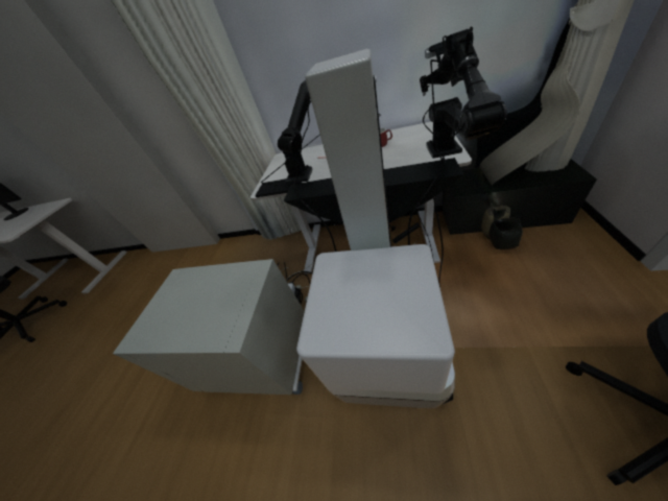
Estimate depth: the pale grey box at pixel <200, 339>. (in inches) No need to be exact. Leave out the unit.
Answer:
37
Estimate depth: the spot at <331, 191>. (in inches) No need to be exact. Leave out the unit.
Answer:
37
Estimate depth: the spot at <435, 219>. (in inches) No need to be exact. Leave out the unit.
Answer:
79
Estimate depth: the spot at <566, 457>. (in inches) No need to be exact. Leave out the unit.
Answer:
36
